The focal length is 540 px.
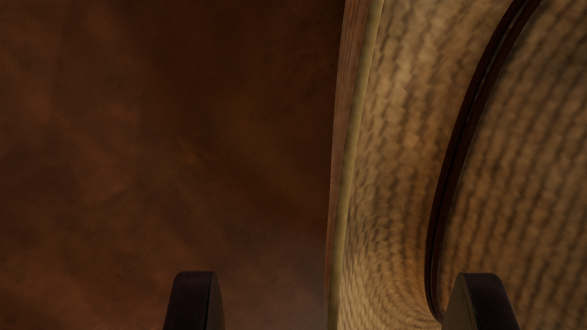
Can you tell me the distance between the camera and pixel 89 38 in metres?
0.127

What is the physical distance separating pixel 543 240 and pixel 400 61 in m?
0.057

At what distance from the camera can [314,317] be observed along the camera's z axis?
0.837 ft

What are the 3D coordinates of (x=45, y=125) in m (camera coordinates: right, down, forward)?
(-0.062, -0.010, 0.135)

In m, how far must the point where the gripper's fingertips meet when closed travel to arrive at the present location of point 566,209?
0.061

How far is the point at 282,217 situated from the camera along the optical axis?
20.0 centimetres

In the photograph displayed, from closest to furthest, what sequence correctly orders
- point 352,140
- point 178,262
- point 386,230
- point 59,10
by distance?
point 352,140
point 59,10
point 386,230
point 178,262

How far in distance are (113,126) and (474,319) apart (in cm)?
10.2

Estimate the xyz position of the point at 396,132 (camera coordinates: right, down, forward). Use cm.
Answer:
(2.8, -0.9, 14.8)

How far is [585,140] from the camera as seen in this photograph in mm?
122

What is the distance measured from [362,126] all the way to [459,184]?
0.097ft

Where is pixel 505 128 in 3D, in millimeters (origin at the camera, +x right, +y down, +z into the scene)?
(51, -9, 132)

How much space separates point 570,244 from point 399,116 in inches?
2.04

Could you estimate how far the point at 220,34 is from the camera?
0.143 meters

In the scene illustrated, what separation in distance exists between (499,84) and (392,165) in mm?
36

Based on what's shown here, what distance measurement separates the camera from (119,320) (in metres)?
0.191

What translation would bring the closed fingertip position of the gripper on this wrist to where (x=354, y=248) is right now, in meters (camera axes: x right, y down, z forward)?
(0.010, 0.000, 0.058)

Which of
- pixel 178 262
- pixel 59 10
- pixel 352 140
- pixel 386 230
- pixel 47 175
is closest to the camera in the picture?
pixel 352 140

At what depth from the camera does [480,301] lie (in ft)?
0.287

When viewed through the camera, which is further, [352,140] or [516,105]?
[516,105]

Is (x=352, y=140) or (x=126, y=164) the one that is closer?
(x=352, y=140)

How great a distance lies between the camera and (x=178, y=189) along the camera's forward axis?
0.168m

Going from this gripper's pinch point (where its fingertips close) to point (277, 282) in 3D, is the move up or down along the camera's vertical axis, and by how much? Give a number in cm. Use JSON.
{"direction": "down", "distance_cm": 2.4}

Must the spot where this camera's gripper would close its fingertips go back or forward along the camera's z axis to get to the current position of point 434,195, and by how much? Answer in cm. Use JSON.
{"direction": "forward", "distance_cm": 4.5}

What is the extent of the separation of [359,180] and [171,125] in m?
0.055

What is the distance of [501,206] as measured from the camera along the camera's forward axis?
0.443 feet
